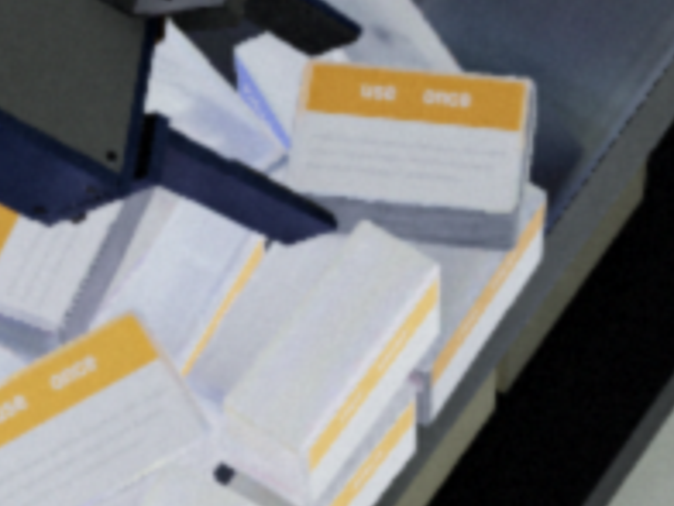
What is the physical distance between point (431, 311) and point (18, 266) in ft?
0.51

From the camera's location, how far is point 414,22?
119.6 centimetres

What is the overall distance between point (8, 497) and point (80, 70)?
152 mm

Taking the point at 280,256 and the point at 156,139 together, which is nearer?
the point at 156,139

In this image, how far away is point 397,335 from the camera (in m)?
1.08

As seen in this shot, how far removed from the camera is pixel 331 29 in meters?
1.15

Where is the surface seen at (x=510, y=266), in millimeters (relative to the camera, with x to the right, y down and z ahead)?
(65, 5, 1170)

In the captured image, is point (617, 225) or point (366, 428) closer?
point (366, 428)

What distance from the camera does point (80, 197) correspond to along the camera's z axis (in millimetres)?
1045

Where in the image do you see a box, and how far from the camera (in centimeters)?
(448, 180), 112.6 centimeters

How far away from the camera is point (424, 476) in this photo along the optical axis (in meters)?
1.55

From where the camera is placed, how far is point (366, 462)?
3.690ft

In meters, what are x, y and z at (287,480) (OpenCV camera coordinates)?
(-0.017, 0.079, 1.088)

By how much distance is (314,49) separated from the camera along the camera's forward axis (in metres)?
1.17

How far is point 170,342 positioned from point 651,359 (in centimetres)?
53.8

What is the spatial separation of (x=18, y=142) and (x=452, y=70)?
0.753 feet

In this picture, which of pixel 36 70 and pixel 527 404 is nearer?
pixel 36 70

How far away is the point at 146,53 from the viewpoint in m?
1.06
